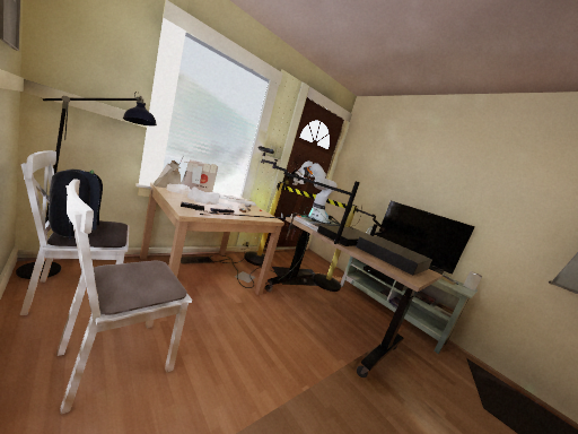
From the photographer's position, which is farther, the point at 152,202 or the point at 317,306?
the point at 317,306

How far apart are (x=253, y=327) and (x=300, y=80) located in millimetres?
2669

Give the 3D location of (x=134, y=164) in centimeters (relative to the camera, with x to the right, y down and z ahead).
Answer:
(-134.2, -45.7, 204.9)

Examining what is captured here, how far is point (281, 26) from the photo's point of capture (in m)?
2.23

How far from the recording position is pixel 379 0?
62.13 inches

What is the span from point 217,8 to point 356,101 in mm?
2141

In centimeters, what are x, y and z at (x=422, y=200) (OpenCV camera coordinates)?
(153.3, -18.8, 269.5)

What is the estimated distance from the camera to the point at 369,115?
3266 mm

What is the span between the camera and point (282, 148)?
294.1 centimetres

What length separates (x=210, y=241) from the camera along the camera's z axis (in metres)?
2.77

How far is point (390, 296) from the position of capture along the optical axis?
251.5 centimetres

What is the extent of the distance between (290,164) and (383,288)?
76.18 inches

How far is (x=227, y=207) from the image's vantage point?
6.722ft

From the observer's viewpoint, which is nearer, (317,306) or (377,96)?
(317,306)

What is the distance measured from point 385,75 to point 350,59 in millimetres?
437

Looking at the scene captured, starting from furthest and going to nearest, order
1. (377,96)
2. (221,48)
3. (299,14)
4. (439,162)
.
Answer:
(377,96) > (439,162) > (221,48) > (299,14)

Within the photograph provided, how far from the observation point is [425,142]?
271.8 cm
